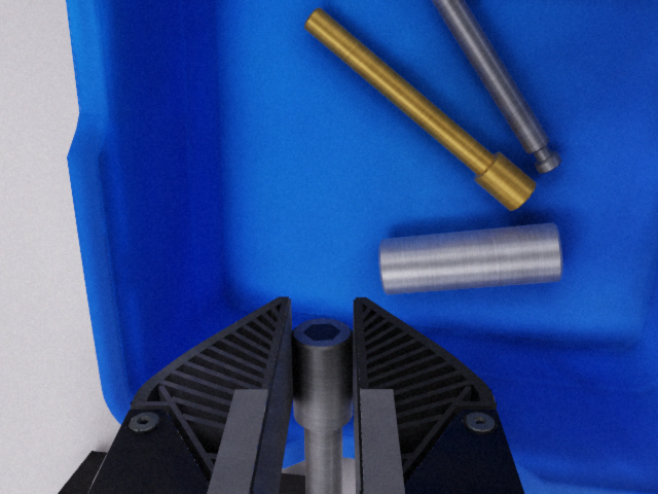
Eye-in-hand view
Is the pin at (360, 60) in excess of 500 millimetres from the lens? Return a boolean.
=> False
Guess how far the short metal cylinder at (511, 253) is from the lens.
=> Roughly 242 millimetres.
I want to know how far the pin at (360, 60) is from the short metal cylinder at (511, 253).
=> Roughly 95 millimetres.
